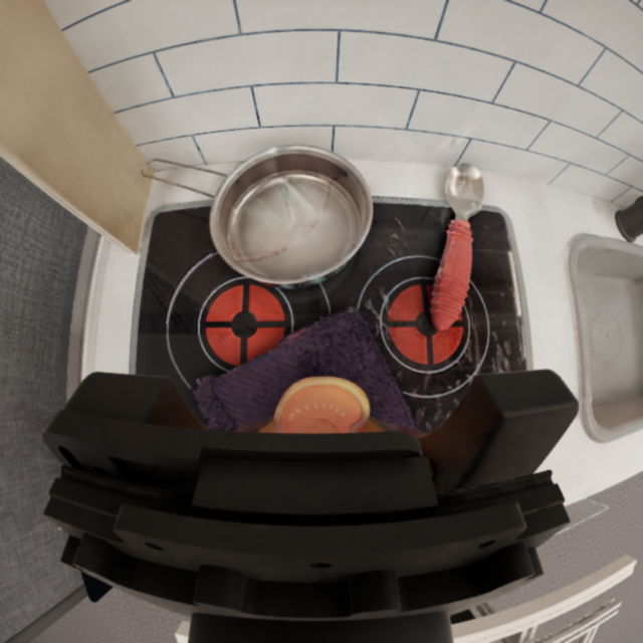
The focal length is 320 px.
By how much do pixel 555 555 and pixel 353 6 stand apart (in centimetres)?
141.0

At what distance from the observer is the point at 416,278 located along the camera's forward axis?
0.199 meters

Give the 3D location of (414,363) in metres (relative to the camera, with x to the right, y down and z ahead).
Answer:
(0.057, 0.026, 0.189)

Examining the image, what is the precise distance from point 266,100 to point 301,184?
6.5cm

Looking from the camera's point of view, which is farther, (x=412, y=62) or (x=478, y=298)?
(x=478, y=298)

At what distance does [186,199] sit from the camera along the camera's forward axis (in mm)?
214

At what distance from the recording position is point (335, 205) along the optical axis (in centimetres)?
20.7

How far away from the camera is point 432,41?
0.113 meters

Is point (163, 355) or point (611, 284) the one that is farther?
point (611, 284)

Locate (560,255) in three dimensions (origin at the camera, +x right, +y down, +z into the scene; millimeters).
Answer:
(197, -54, 209)

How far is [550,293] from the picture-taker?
203mm

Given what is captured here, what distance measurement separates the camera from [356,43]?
12.0 centimetres

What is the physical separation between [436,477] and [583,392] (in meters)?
0.213

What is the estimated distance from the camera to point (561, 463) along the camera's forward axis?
0.179m

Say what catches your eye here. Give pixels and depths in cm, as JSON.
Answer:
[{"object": "spoon", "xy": [465, 194], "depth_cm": 21.0}, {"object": "silver pot", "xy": [281, 205], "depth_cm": 20.7}]

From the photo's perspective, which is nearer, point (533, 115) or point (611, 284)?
point (533, 115)

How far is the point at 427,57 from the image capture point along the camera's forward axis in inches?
4.90

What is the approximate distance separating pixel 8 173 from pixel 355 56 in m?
0.279
